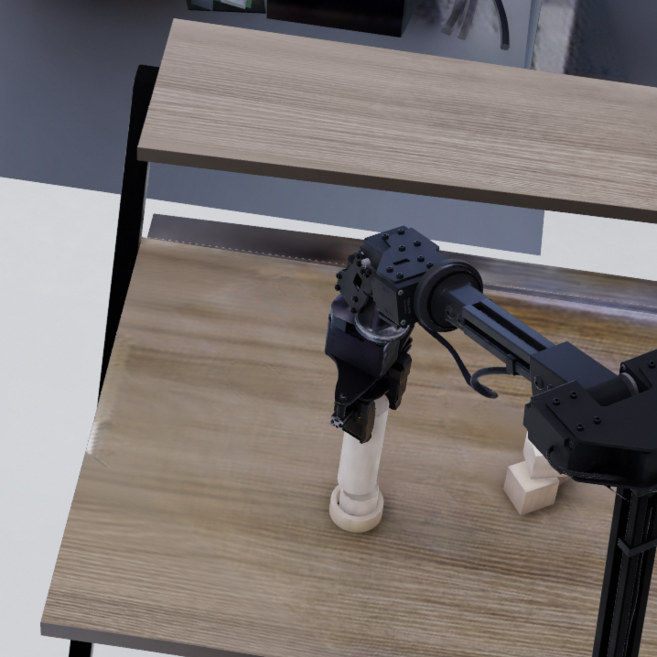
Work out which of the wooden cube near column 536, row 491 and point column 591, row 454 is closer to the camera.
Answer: Point column 591, row 454.
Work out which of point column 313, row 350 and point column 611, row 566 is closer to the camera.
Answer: Point column 611, row 566.
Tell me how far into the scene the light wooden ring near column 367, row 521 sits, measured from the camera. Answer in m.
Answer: 1.69 m.
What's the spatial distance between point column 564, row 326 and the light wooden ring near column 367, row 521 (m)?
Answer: 0.29 m.
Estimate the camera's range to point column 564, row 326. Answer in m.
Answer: 1.87 m.
